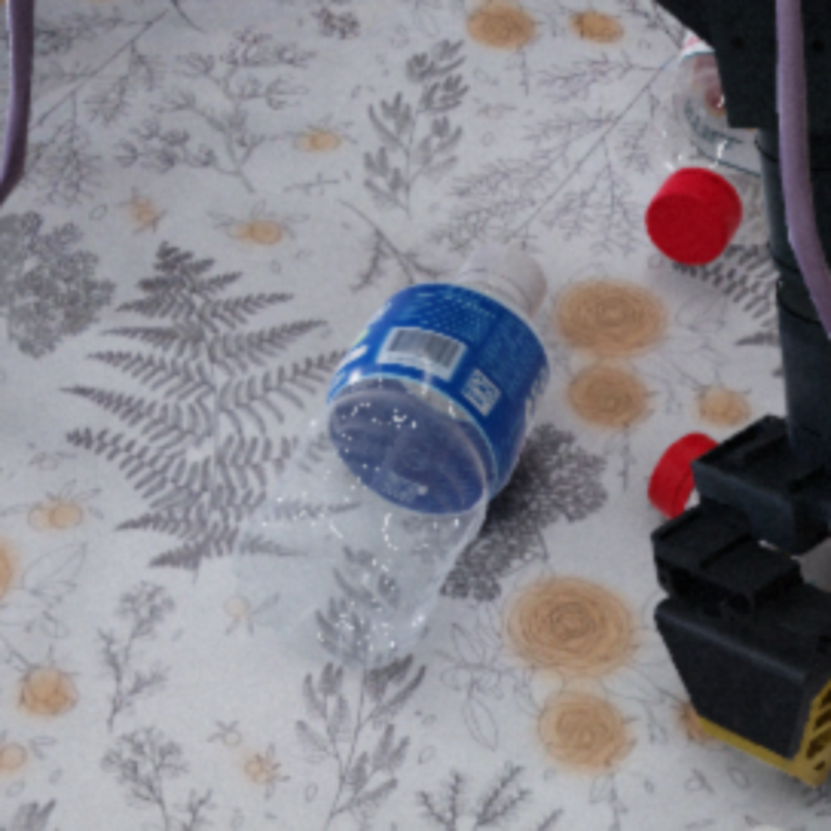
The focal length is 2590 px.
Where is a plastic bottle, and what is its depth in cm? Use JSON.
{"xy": [395, 533], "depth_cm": 75.9}
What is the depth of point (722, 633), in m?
0.734
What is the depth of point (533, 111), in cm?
100.3
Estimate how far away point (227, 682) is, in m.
0.785
